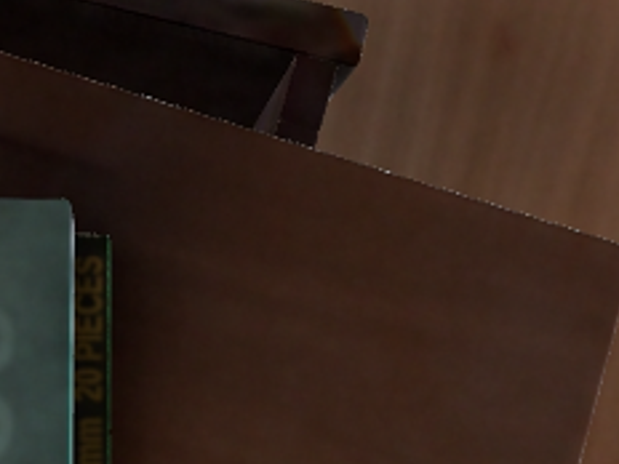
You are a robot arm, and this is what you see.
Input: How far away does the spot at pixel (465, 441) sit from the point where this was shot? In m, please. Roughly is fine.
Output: About 0.24 m.
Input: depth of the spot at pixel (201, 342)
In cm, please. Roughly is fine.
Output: About 23 cm.
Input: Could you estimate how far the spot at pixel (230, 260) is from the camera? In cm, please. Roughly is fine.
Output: About 24 cm.
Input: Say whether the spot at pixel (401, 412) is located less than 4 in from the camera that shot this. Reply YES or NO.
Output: NO.
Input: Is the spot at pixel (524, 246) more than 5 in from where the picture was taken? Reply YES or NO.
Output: YES.
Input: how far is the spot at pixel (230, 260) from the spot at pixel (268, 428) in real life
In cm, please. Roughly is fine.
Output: About 3 cm.
